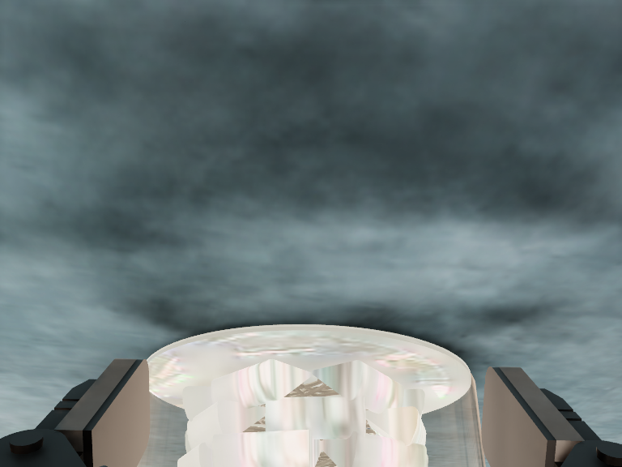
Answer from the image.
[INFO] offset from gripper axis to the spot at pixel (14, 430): Left by 123 mm / down by 59 mm
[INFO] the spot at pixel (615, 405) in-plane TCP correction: Right by 101 mm / down by 29 mm
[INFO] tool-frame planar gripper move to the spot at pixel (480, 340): Right by 42 mm / up by 11 mm
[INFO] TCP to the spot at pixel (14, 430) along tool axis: 94 mm
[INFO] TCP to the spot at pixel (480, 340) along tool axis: 8 mm
